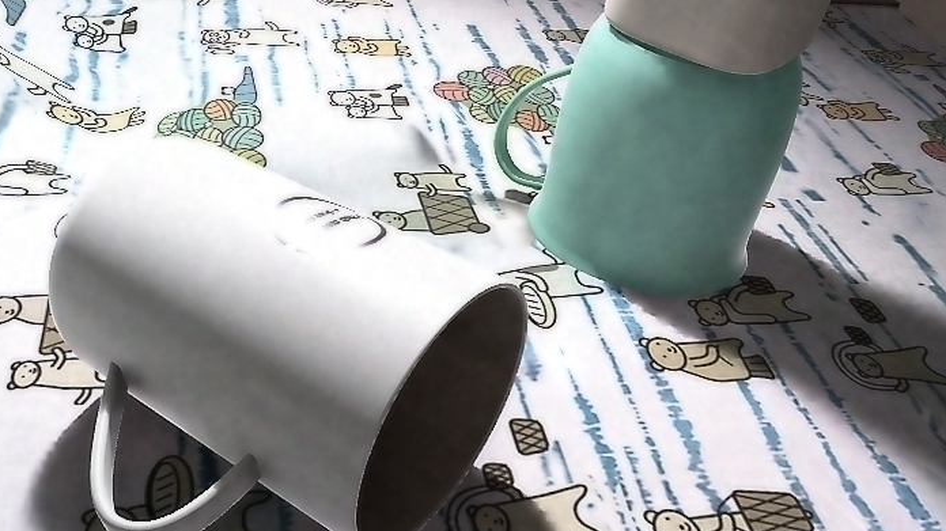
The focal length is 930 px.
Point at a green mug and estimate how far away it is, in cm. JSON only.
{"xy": [680, 151], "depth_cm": 31.9}
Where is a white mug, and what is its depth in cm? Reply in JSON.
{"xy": [328, 359], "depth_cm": 21.2}
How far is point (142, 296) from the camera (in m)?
0.235
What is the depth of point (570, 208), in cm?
35.7
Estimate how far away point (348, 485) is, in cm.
21.2
